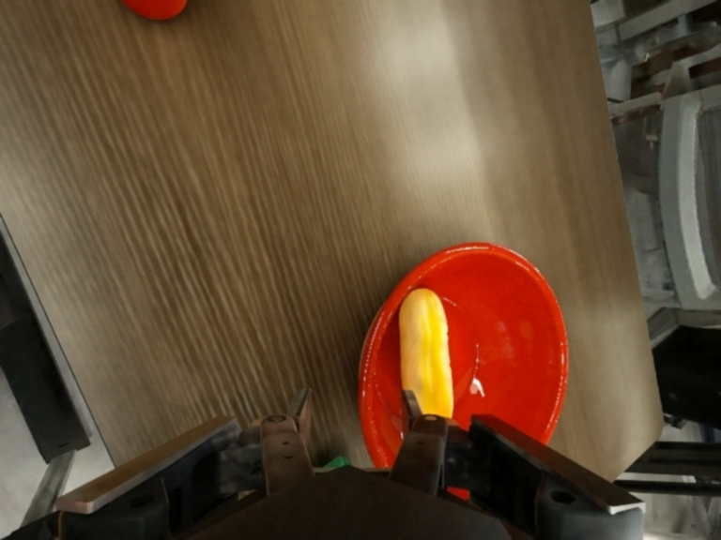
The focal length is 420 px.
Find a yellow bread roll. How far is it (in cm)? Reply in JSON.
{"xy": [424, 361], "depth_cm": 26.4}
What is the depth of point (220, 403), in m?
0.235
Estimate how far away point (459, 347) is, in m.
0.307
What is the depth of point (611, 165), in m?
0.392
